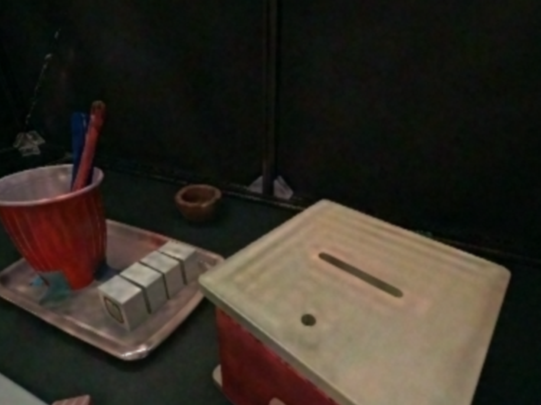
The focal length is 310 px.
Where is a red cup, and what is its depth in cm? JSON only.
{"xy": [61, 242], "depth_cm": 29.0}
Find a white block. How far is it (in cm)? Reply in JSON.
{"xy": [156, 286], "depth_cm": 29.4}
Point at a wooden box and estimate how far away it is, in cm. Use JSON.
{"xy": [383, 309], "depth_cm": 17.6}
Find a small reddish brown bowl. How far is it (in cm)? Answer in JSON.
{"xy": [191, 196], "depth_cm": 48.7}
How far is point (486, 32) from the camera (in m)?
0.318
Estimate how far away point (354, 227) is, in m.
0.251
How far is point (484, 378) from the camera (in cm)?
25.5
